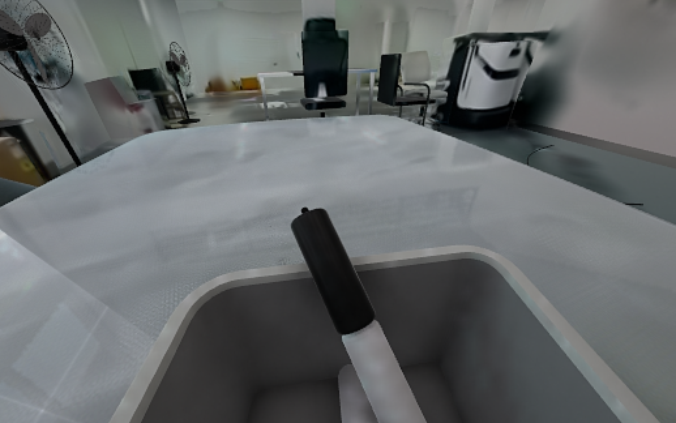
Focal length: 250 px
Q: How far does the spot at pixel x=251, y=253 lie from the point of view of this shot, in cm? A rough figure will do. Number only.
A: 20
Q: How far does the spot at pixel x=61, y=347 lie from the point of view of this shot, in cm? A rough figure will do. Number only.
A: 13
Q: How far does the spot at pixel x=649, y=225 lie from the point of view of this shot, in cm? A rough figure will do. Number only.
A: 25
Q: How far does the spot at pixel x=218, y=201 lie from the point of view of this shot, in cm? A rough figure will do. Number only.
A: 28
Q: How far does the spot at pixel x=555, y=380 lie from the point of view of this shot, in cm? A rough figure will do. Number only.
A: 7
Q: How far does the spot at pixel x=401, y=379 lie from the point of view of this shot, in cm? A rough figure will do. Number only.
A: 7
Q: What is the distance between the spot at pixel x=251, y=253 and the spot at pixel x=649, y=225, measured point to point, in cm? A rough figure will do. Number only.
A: 36
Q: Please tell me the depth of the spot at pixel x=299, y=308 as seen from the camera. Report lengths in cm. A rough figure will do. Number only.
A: 10
